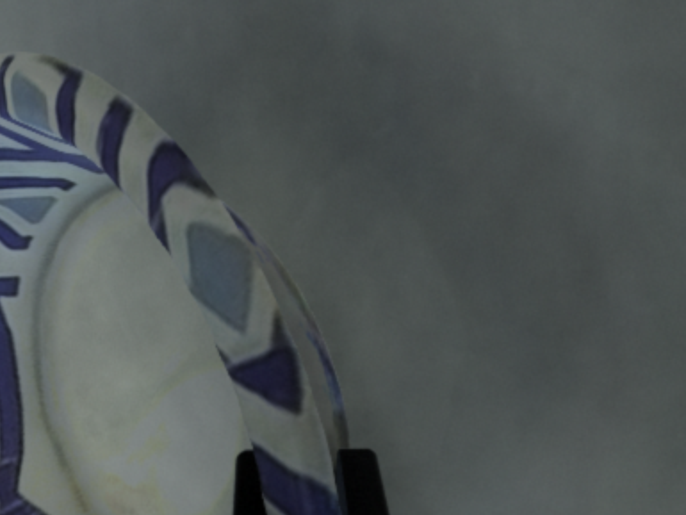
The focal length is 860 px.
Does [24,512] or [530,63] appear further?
[24,512]

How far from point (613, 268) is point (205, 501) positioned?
0.322 feet

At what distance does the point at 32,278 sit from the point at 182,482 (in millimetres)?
65

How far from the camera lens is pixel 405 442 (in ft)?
0.654

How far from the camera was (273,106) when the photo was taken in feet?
0.694

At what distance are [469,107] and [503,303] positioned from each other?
0.130ft

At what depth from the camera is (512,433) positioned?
7.05 inches

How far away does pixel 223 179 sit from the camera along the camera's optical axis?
228 millimetres

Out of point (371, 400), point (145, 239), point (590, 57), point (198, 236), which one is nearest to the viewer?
point (198, 236)

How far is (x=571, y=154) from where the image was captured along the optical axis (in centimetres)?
16.2

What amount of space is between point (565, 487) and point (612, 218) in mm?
55

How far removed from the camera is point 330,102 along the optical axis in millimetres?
199

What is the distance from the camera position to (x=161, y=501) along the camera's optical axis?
0.198 m

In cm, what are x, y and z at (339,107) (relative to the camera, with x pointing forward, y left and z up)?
(19.7, 0.1, 3.4)

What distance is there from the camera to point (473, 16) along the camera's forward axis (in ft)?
0.562

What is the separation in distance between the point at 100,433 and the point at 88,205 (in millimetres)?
58

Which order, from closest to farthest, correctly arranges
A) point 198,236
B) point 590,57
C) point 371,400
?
1. point 198,236
2. point 590,57
3. point 371,400

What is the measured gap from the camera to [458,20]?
0.569ft

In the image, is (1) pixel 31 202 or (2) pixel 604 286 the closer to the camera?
(2) pixel 604 286

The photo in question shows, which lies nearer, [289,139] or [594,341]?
[594,341]

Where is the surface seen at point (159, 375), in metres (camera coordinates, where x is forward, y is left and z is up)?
(0.189, 0.041, -0.026)

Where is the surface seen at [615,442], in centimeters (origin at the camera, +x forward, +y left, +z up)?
(16.4, -5.1, -3.5)

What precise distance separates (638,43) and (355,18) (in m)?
0.063
